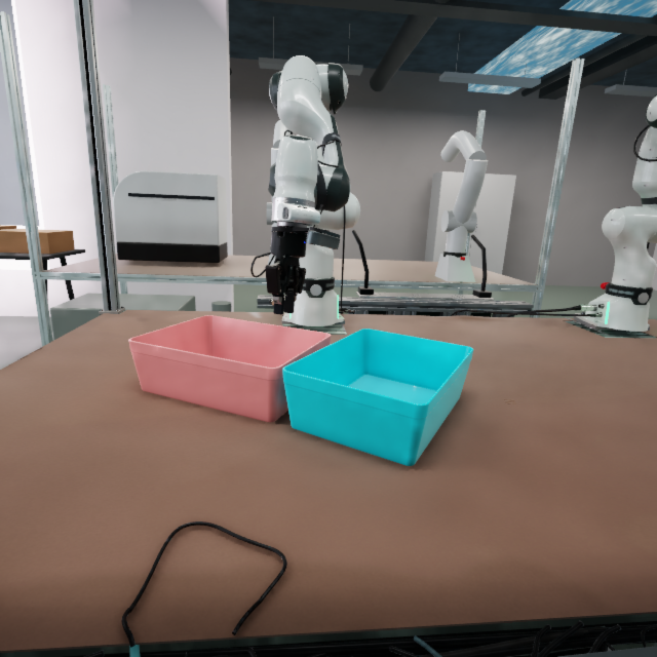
[request] Ranking the pink bin at 190,359 and the blue bin at 362,376 by distance from the camera, which comes out farther?
A. the pink bin B. the blue bin
[reply] B
[request] dist the pink bin at 190,359 to the blue bin at 362,376?
A. 1555mm B. 185mm C. 377mm D. 765mm
[reply] C
[request] Camera distance of point 141,368?
A. 1556mm B. 3039mm C. 408mm D. 797mm
[reply] D
[request] Which is further off, point 344,624 or point 411,326?
A. point 344,624 B. point 411,326
[reply] B
[request] Find the distance between point 591,417 and the camera.
A. 791mm B. 1647mm
[reply] A
[request] Could you work out the distance between point 520,443 and point 344,363?
A. 349mm B. 751mm C. 1615mm
[reply] A
[request] Point 344,363: how much farther than point 520,443?
A. 176mm B. 87mm
[reply] A
